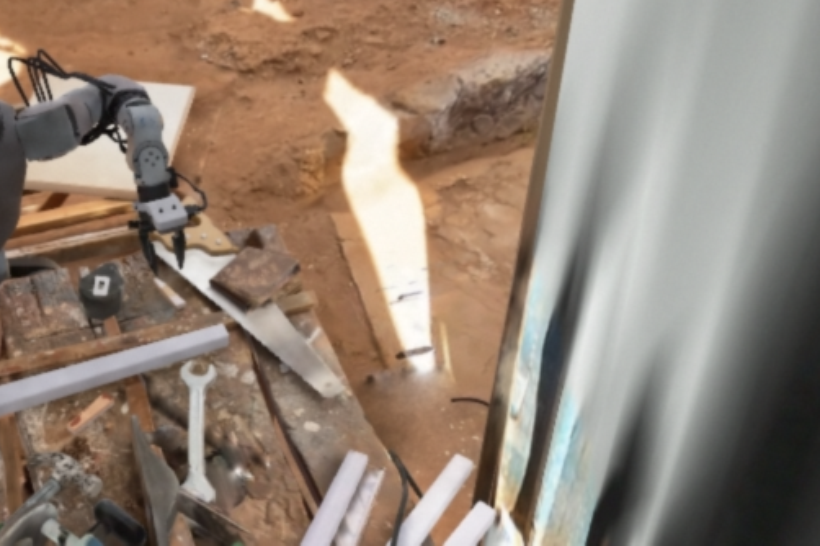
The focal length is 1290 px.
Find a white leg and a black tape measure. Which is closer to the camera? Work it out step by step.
White leg: pixel (347, 487), depth ≈ 176.2 cm
Black tape measure: pixel (98, 293), depth ≈ 197.4 cm
Depths: 176.2 < 197.4
Closer to the camera: white leg
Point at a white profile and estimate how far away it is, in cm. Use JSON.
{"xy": [79, 375], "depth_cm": 187.2}
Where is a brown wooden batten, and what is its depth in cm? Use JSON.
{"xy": [40, 362], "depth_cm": 189.9}
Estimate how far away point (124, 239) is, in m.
2.609
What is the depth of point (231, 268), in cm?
205.0
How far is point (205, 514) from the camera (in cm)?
170.4
